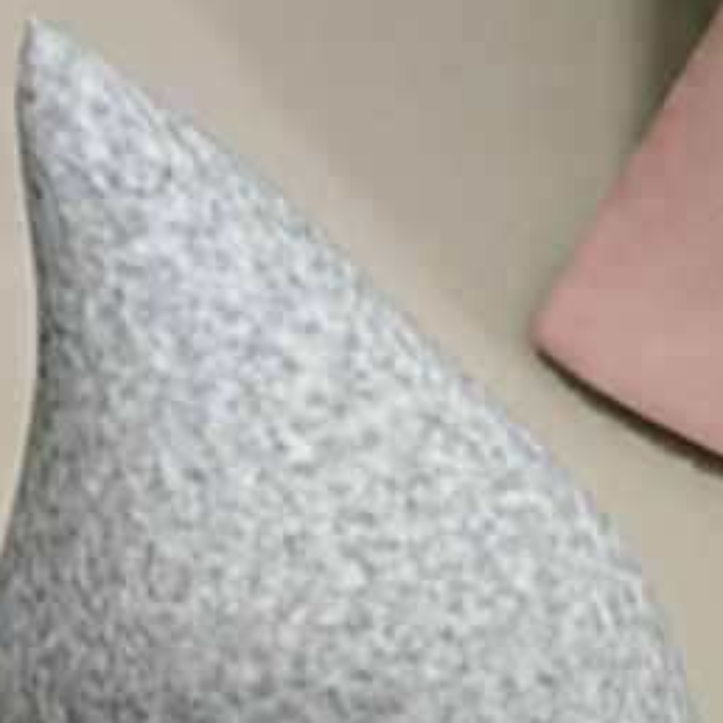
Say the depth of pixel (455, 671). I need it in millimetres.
91
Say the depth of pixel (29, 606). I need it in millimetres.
96
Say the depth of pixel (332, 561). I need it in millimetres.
88
